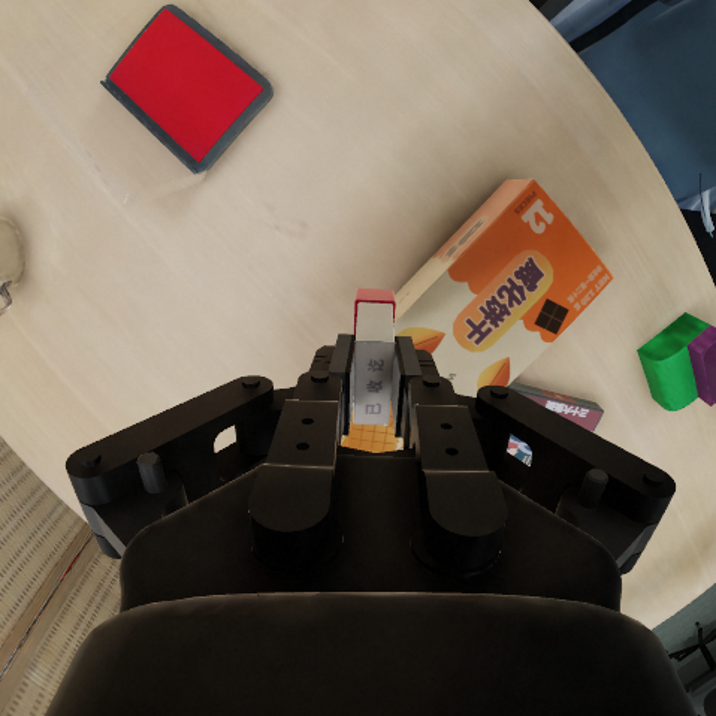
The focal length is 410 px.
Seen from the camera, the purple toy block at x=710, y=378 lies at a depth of 246 millimeters.
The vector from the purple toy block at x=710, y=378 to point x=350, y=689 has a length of 361 millimeters.
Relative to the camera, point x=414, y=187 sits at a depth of 264 millimeters.
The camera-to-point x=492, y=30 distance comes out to 214 millimeters.
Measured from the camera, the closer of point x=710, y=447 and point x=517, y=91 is point x=517, y=91.
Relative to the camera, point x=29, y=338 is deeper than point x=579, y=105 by 93 millimeters.
